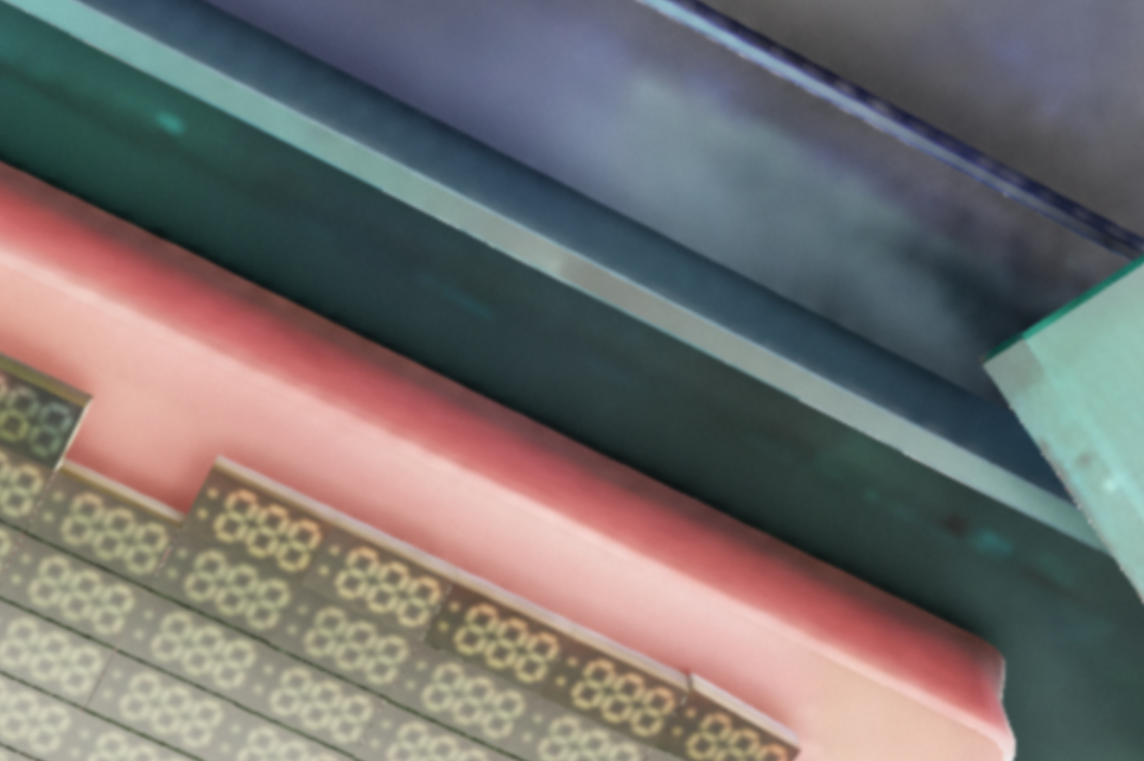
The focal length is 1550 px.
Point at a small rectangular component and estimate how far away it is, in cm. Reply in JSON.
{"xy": [381, 576], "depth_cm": 21.7}
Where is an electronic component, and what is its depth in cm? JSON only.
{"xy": [736, 736], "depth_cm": 22.3}
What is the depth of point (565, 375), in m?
0.240
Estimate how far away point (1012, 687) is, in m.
0.254
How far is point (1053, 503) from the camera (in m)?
0.208
